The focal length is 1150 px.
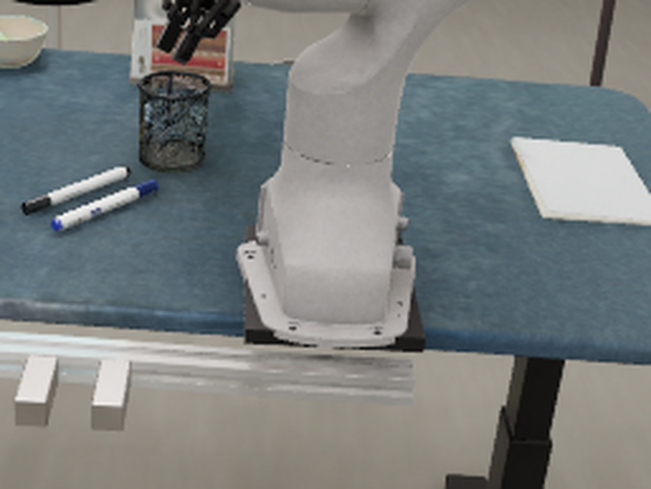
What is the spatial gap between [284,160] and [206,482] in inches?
40.46

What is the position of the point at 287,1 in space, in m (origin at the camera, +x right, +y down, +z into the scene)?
(-0.034, -0.219, 1.021)

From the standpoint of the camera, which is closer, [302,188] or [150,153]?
[302,188]

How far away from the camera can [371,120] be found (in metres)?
1.092

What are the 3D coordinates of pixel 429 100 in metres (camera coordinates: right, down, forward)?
(0.151, -0.211, 1.676)

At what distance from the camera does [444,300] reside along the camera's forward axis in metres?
1.205

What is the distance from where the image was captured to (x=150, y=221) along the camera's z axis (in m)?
1.289

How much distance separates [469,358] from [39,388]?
147.5cm

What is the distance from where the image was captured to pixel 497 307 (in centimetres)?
120.2

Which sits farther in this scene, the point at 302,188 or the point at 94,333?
the point at 94,333

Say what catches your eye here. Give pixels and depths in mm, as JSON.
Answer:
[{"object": "white notepad", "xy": [601, 176], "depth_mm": 1485}, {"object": "cream bowl", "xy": [11, 54], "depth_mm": 1605}, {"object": "black pen cup", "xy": [176, 155], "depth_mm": 1387}]

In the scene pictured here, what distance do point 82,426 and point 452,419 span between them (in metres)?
0.694

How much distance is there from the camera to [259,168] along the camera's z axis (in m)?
1.431

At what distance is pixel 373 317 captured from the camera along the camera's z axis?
1.110 m

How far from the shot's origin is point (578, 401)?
2.341m

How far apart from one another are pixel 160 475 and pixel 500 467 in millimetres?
643

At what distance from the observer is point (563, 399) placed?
92.26 inches
